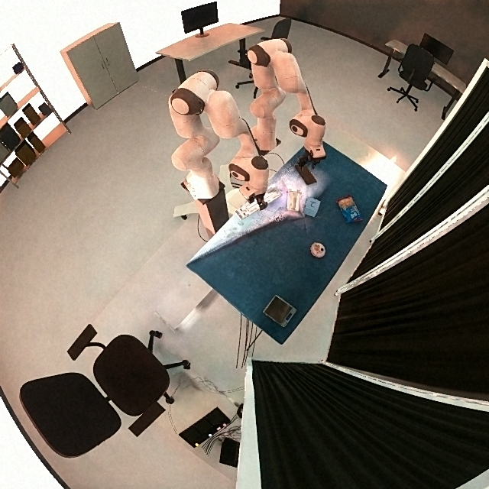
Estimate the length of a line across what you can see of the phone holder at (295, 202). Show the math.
Real span ≈ 10.5 cm
Endpoints: (292, 210), (295, 191)
Apparent span = √((295 − 292)² + (210 − 191)²) = 19 px
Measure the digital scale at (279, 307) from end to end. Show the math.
Real span ≈ 10.5 cm
Endpoints: (273, 320), (286, 301)
Apparent span = √((286 − 273)² + (320 − 301)²) = 23 px
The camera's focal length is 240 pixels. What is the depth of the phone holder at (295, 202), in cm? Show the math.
Distance from the camera = focal length × real span ÷ apparent span = 240 × 10.5 ÷ 19 = 132.6 cm
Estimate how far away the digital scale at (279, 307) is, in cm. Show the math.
Distance from the camera = focal length × real span ÷ apparent span = 240 × 10.5 ÷ 23 = 109.6 cm
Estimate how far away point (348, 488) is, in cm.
15.8
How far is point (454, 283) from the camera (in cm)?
55.3
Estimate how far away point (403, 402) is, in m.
0.470
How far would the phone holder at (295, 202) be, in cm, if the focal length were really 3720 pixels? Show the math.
Distance from the camera = focal length × real span ÷ apparent span = 3720 × 10.5 ÷ 19 = 2055.8 cm
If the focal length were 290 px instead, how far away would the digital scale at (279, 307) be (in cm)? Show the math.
Distance from the camera = focal length × real span ÷ apparent span = 290 × 10.5 ÷ 23 = 132.4 cm
